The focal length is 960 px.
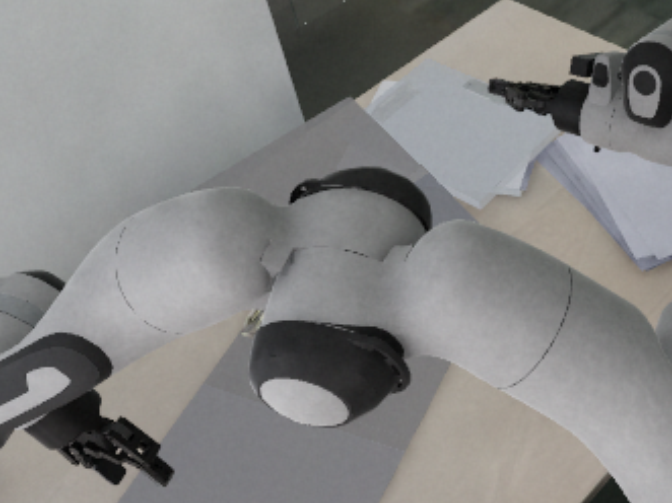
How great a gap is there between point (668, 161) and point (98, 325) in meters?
0.727

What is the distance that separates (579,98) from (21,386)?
760mm

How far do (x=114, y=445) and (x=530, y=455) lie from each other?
48.3cm

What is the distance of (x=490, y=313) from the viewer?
2.234ft

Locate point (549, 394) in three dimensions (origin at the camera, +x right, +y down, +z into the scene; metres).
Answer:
(0.159, 0.107, 0.710)

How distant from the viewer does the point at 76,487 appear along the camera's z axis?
1322mm

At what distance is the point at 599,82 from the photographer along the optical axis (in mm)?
1212

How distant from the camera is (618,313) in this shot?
0.714m

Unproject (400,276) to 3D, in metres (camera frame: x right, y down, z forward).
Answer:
(0.049, 0.018, 0.718)

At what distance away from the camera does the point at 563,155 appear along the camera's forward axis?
59.69 inches

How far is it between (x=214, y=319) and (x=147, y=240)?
8.1cm

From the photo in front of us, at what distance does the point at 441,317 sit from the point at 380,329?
4.6cm

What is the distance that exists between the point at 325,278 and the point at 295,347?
5.7 centimetres

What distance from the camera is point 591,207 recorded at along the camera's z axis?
143.6 centimetres

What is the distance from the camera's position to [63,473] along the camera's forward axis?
134.1cm

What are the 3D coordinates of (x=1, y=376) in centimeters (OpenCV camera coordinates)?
(-27.1, 9.9, 86.5)

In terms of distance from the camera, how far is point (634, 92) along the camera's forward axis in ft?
3.743

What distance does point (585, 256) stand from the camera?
1.378 metres
